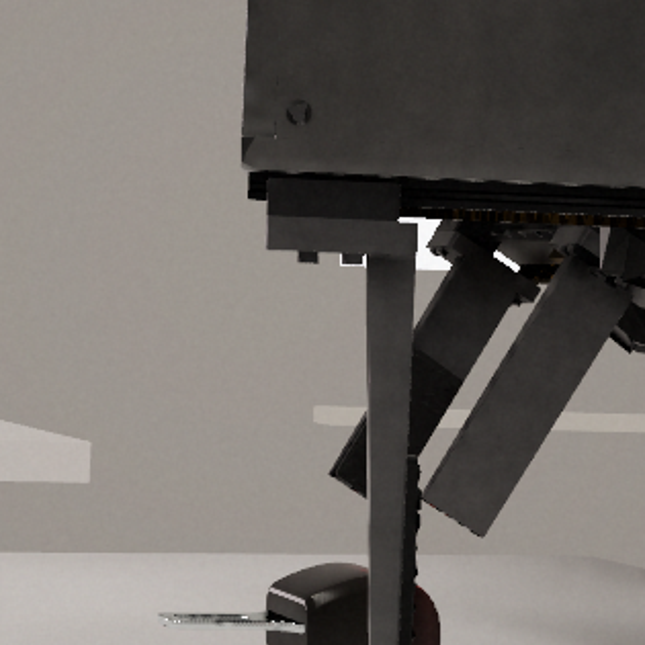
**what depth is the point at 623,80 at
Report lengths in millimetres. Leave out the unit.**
513

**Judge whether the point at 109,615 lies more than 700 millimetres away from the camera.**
Yes

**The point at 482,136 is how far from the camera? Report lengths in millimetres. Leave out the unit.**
513

